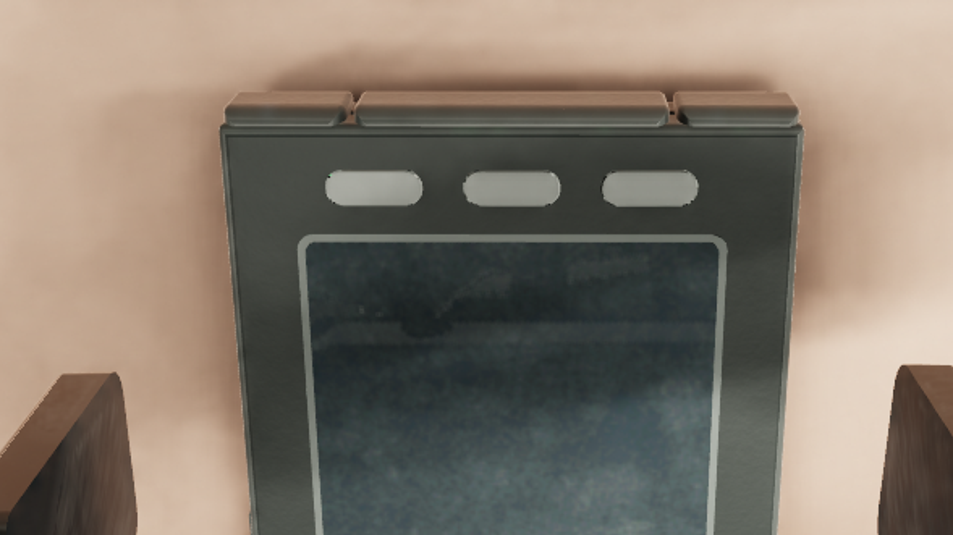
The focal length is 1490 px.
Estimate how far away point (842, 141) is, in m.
0.198
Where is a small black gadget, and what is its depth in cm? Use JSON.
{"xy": [592, 314], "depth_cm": 19.0}
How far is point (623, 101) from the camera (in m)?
0.186
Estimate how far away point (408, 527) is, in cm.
20.2
